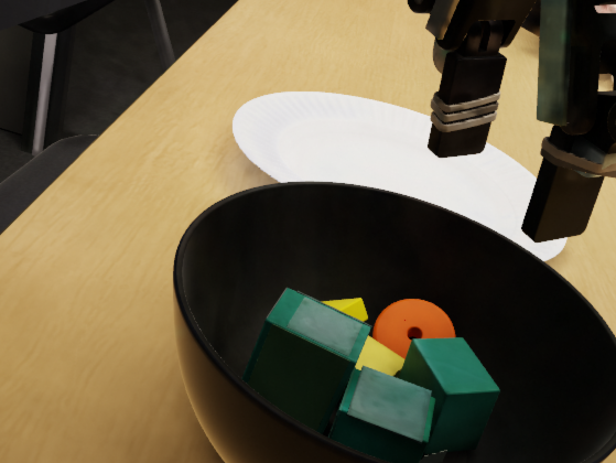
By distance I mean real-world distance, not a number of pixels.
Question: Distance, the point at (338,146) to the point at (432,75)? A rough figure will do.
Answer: approx. 10 inches

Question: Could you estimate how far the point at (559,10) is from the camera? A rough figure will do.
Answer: approx. 8 inches

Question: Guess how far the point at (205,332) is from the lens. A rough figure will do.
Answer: approx. 12 inches

